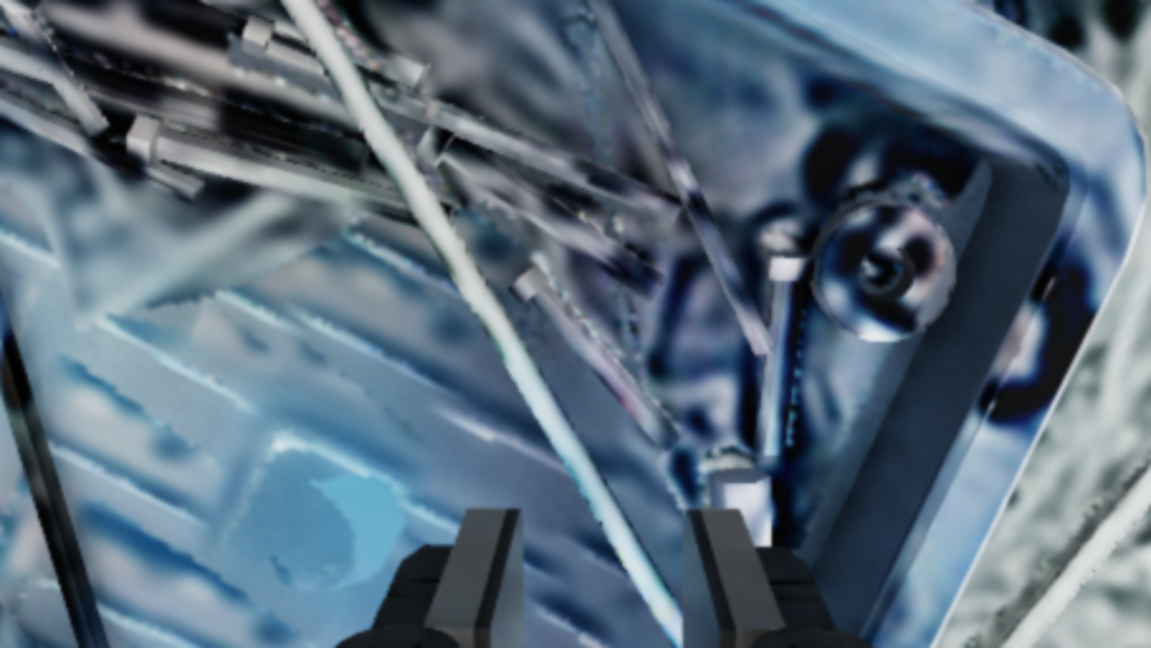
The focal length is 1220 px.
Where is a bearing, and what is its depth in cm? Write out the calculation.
Location: (833, 264)
Edges: (882, 199), (882, 341)
Span in the image = 341 - 199 = 142 px
True span ≈ 2.5 cm
Depth = focal length × true span / span in the image = 1220 × 2.5 / 142 = 21.5 cm
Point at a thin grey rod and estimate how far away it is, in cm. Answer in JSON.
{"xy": [603, 175], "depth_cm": 21.5}
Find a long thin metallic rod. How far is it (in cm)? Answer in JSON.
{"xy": [24, 401], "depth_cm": 22.5}
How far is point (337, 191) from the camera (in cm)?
21.7
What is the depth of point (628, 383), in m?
0.224
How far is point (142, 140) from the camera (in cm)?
21.2
